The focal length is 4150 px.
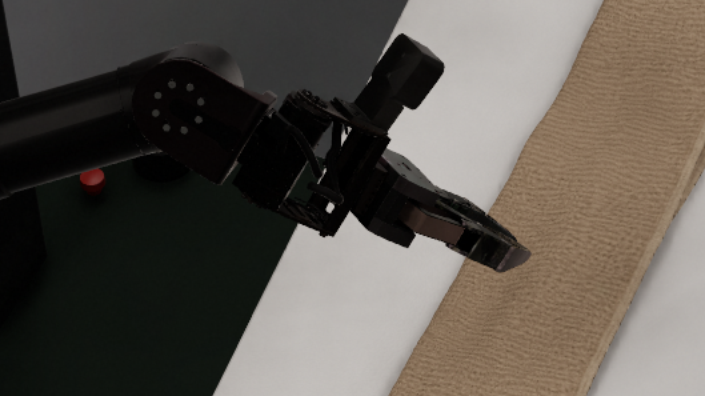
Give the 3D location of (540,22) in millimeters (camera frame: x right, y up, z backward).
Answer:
(179, 168, -3955)

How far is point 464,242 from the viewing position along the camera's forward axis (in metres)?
3.493

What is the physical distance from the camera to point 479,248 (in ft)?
11.453

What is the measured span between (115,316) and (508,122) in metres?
0.645

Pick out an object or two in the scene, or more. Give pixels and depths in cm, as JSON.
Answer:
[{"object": "long brown towel", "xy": [617, 183], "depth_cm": 379.1}]

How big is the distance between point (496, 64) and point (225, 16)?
1.228 metres

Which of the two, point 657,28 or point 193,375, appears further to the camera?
point 193,375

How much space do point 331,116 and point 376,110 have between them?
41 millimetres

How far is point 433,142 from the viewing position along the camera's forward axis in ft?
12.656

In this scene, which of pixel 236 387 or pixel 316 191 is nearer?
pixel 316 191

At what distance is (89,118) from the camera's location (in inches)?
133.67

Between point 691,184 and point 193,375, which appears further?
point 193,375

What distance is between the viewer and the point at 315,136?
3401mm

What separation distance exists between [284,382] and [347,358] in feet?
0.199

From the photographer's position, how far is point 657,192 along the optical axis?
148.97 inches

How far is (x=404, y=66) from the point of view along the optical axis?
3.415 meters

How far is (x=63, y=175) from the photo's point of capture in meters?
3.427

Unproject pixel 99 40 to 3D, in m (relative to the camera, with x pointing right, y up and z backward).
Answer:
(-0.310, 0.192, -5.092)
